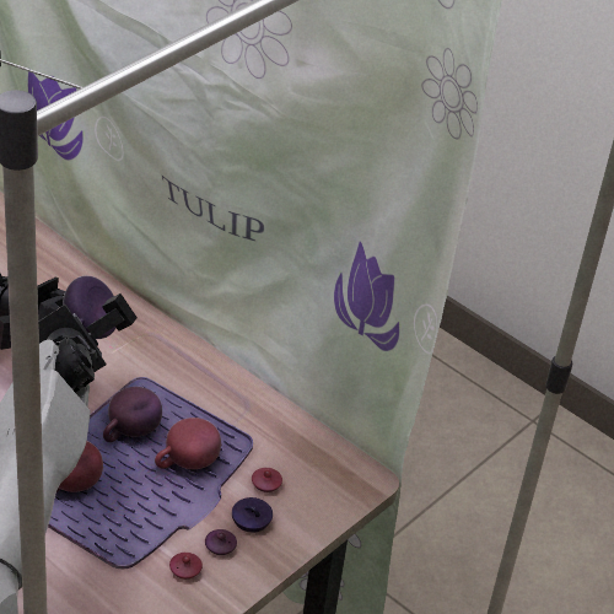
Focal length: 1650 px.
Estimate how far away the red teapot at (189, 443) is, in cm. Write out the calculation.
Physical size ≈ 8.1 cm
Edges: (165, 443), (221, 443)
Apparent size = 221 - 165 = 56 px
Depth = focal length · physical size / apparent size = 1650 · 8.1 / 56 = 238.7 cm
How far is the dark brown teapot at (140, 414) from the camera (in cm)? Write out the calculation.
Physical size ≈ 8.0 cm
Edges: (108, 414), (162, 414)
Apparent size = 162 - 108 = 54 px
Depth = focal length · physical size / apparent size = 1650 · 8.0 / 54 = 244.4 cm
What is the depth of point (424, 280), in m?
2.24
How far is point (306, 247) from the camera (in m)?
2.40
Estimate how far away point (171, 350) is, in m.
2.62
